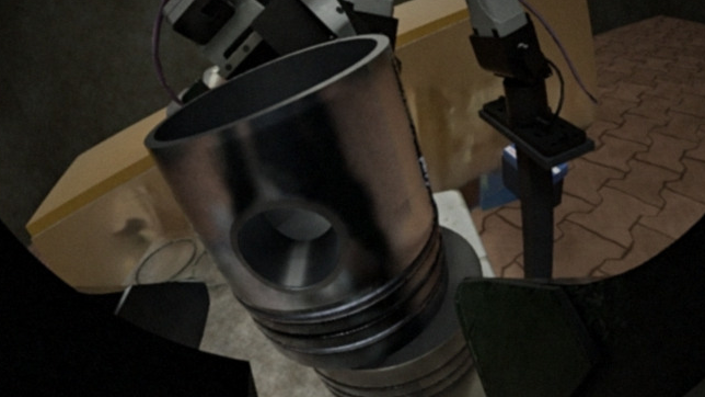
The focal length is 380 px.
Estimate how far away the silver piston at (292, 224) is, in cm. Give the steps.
Actual size ≈ 8.8 cm
Edge pixels: (211, 259), (425, 167)
Size in pixels = √((425 - 211)² + (259 - 167)²) = 233 px
Distance from the camera = focal length · actual size / size in pixels = 380 · 8.8 / 233 = 14.4 cm
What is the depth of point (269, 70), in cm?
19.6
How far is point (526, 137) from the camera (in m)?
0.445
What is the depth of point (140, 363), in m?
0.016
